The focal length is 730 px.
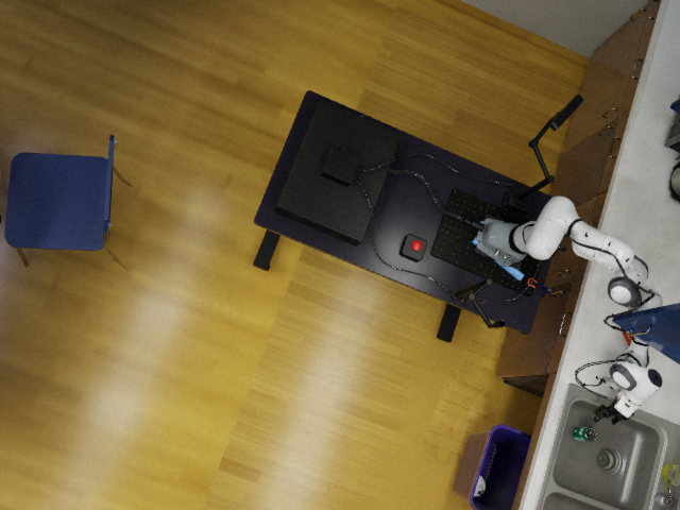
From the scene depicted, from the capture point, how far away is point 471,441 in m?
3.59

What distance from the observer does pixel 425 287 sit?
2.89 meters

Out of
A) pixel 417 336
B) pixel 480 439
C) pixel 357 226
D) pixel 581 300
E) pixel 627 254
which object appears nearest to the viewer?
pixel 627 254

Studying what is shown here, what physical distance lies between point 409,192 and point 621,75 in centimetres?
148.0

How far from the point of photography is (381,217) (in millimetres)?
2904

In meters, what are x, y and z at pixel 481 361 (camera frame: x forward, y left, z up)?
(3.791, -0.741, -0.558)

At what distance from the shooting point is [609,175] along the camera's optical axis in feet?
10.91

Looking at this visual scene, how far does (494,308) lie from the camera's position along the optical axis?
2.93 m

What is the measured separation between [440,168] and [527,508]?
139.3cm

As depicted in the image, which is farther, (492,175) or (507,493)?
(507,493)

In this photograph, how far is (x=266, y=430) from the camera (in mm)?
3521

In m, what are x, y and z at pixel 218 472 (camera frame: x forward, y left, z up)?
(3.444, 0.578, -1.032)

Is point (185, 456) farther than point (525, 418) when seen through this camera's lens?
No

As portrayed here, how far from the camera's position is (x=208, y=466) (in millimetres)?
3441

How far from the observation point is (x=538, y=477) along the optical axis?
2861 millimetres

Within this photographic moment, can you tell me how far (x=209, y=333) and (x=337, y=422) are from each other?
2.522ft

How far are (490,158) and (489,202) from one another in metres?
1.07

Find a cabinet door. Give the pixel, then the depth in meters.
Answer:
(591, 166), 3.570 meters
